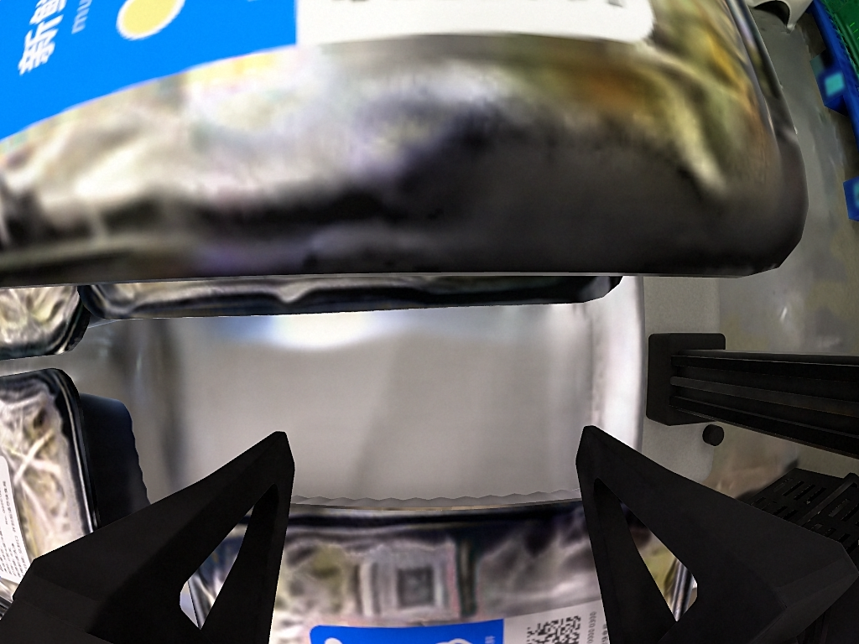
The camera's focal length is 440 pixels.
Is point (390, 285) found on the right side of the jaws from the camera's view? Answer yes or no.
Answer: no
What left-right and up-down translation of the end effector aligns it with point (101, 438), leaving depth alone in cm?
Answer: 14.6 left; 3.1 down
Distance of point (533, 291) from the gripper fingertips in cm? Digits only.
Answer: 5.1
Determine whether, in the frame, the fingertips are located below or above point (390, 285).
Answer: below
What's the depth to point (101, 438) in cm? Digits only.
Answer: 15.0
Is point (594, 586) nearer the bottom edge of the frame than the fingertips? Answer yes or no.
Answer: yes
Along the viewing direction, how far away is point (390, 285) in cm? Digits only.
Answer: 11.8
